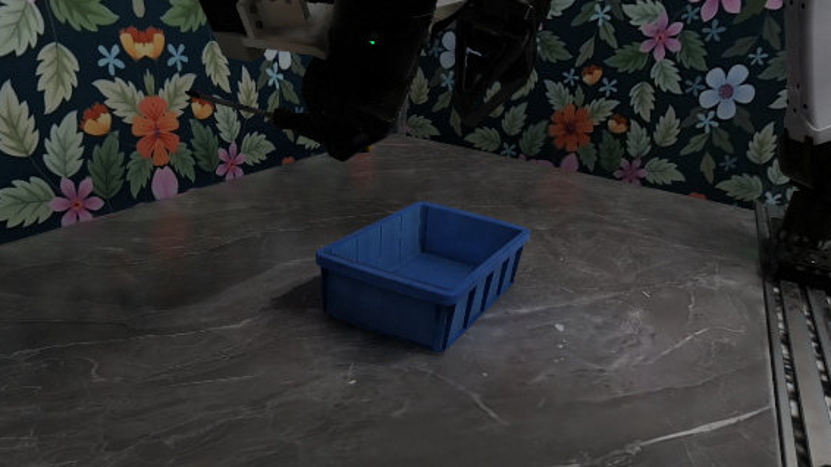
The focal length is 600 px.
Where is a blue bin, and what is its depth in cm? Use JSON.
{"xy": [426, 291], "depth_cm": 46.6}
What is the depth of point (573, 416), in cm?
44.6
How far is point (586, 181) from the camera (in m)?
1.072
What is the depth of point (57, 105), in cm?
63.2
